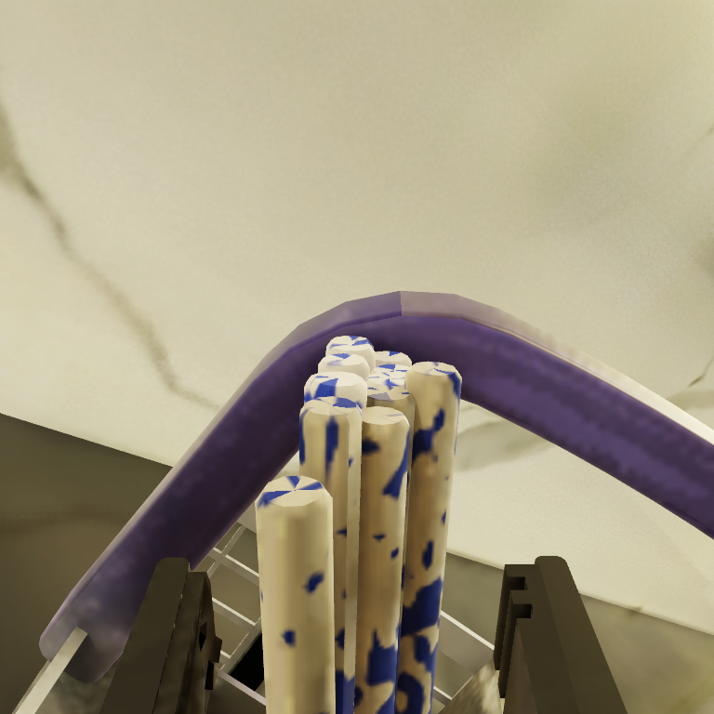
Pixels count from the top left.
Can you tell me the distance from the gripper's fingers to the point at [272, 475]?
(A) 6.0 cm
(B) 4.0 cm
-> B
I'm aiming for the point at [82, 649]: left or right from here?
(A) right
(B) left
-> B
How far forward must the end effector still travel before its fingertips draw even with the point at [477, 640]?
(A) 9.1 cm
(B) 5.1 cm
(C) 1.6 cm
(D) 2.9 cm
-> A
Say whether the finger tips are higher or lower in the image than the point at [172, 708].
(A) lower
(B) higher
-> B
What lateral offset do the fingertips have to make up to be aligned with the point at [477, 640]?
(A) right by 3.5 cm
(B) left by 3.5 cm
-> A
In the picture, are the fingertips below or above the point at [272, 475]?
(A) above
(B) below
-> B
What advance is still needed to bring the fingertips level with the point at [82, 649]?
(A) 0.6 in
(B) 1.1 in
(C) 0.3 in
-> B
